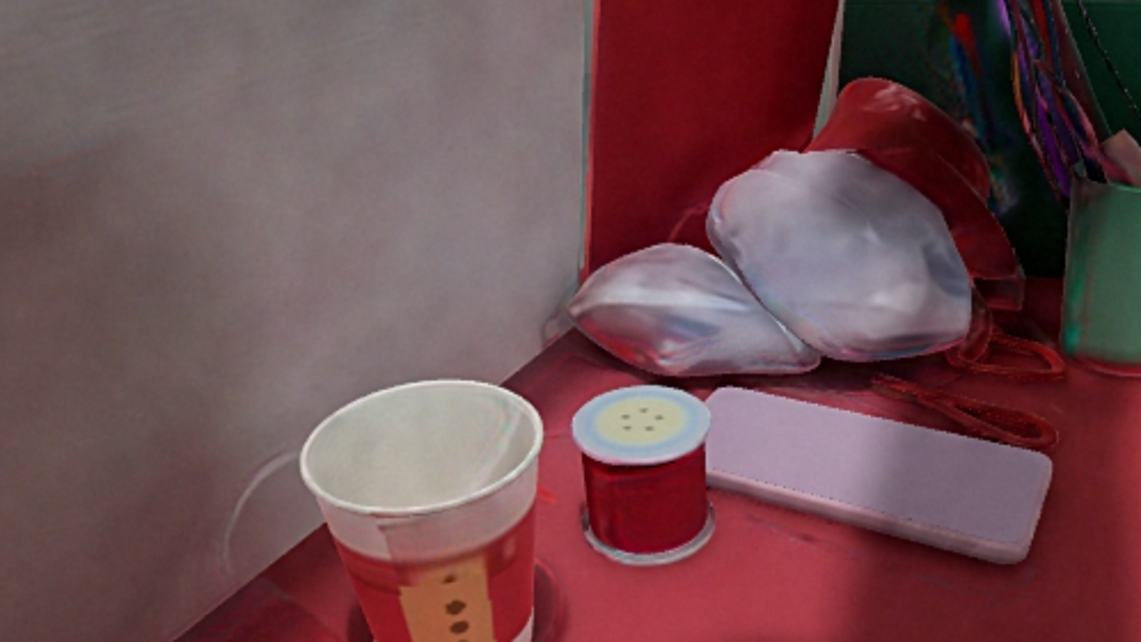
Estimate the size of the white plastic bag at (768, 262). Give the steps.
Physical size ≈ 17.2 cm
Opposite edges: (603, 267), (962, 258)
Apparent size = √((962 - 603)² + (267 - 258)²) = 359 px
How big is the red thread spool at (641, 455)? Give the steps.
Physical size ≈ 6.8 cm
Opposite edges: (640, 385), (645, 566)
Apparent size = √((645 - 640)² + (566 - 385)²) = 181 px
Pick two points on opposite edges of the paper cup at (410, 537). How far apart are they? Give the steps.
Physical size ≈ 6.0 cm
Opposite edges: (332, 537), (536, 537)
Apparent size = 536 - 332 = 204 px
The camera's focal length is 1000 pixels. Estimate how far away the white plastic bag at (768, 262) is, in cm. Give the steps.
Distance from the camera = focal length · physical size / apparent size = 1000 · 17.2 / 359 = 47.9 cm
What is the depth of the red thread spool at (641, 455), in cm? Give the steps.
Distance from the camera = focal length · physical size / apparent size = 1000 · 6.8 / 181 = 37.6 cm
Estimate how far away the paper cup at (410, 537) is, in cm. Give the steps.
Distance from the camera = focal length · physical size / apparent size = 1000 · 6.0 / 204 = 29.4 cm
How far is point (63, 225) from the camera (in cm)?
26.6
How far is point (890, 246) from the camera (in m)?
0.44
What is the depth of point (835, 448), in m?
0.41
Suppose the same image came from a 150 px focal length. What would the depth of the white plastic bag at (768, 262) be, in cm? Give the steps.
Distance from the camera = focal length · physical size / apparent size = 150 · 17.2 / 359 = 7.2 cm
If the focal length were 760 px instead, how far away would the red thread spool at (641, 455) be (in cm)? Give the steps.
Distance from the camera = focal length · physical size / apparent size = 760 · 6.8 / 181 = 28.6 cm
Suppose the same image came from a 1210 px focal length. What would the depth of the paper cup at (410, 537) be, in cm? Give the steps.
Distance from the camera = focal length · physical size / apparent size = 1210 · 6.0 / 204 = 35.6 cm
